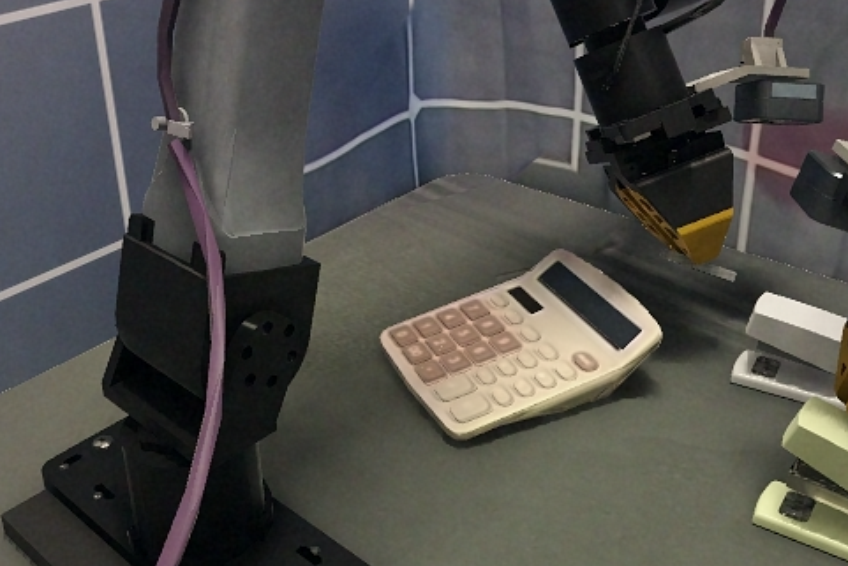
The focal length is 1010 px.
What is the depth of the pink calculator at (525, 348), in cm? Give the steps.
Actual size ≈ 14.7 cm
Opposite edges: (418, 398), (634, 298)
Apparent size = sqrt((634 - 418)^2 + (398 - 298)^2) = 238 px
Distance from the camera = focal length * actual size / apparent size = 1010 * 14.7 / 238 = 62.4 cm
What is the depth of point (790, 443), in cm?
47.4
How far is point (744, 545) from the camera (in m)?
0.49
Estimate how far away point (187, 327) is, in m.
0.42
